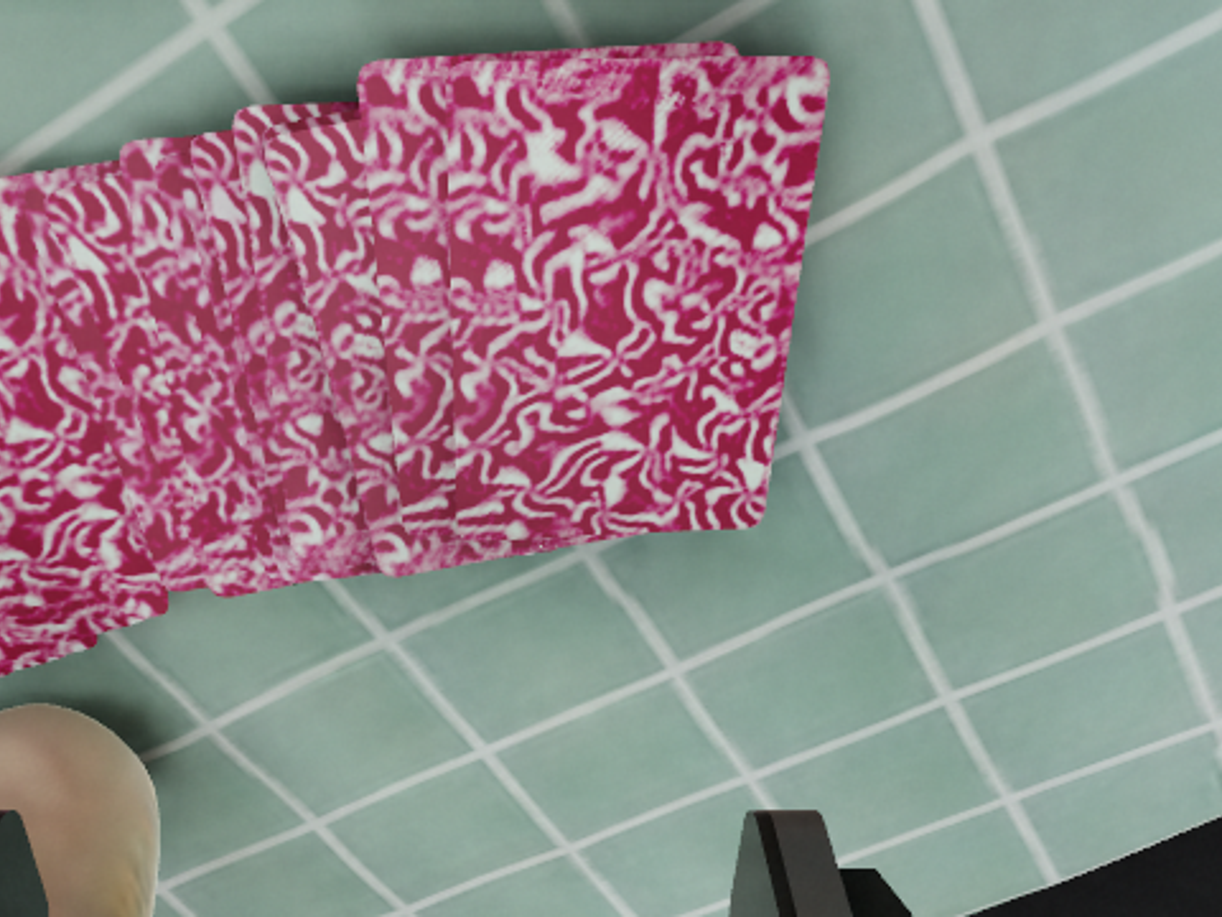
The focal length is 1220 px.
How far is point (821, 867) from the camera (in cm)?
11.5
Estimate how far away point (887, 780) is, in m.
0.279
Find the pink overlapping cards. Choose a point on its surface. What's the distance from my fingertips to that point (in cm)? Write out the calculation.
Where the fingertips would meet: pixel (387, 848), depth ≈ 13.0 cm
Pink overlapping cards: pixel (207, 495), depth ≈ 23.0 cm
Forward = object depth − fingertip depth = 23.0 − 13.0 = 10.0 cm
Right of the fingertips ≈ -4.2 cm
Down from the fingertips ≈ -3.4 cm
Total distance = √(forward² + right² + down²) = √(10.0² + (-4.2)² + (-3.4)²) = 11.4 cm
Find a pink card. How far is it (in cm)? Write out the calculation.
Location: (637, 411)
Edges: (450, 301), (796, 295)
Size in the image = √((796 − 450)² + (301 − 295)²) = 346 px
Actual size ≈ 5.7 cm
Distance = focal length × actual size ÷ size in the image = 1220 × 5.7 ÷ 346 = 20.1 cm
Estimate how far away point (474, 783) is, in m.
0.281
